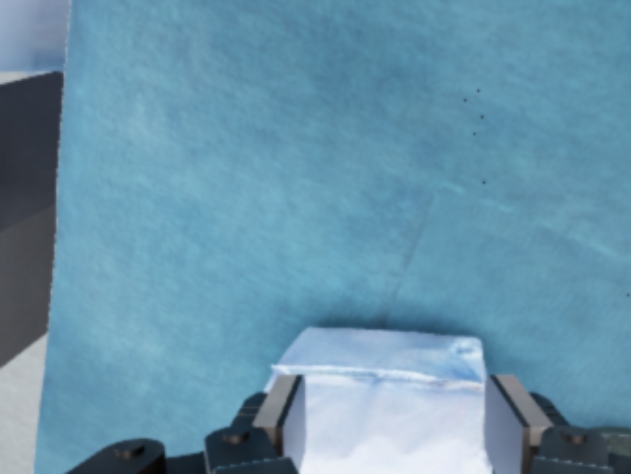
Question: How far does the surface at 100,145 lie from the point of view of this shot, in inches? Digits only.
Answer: 13.4

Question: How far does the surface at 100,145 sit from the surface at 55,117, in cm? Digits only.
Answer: 24.2

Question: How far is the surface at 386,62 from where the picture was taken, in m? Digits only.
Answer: 0.269

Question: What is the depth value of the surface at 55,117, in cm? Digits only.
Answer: 55.0

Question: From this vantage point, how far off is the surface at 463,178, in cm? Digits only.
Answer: 27.7

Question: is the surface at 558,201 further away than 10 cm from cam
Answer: yep

